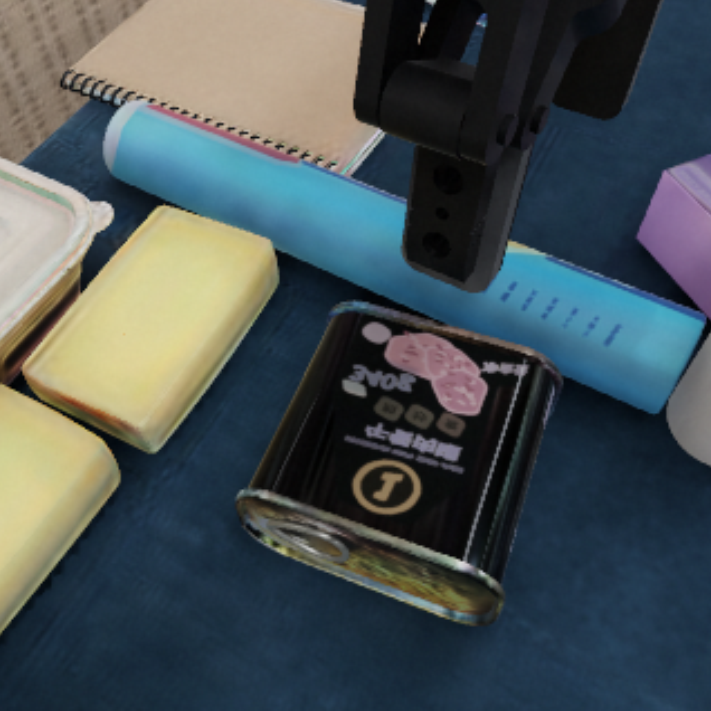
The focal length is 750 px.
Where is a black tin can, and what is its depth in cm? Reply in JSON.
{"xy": [446, 484], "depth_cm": 25.3}
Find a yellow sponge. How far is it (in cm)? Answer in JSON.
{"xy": [126, 372], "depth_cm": 30.7}
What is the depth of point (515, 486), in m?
0.26
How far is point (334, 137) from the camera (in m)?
0.42
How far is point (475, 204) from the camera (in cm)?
14.4
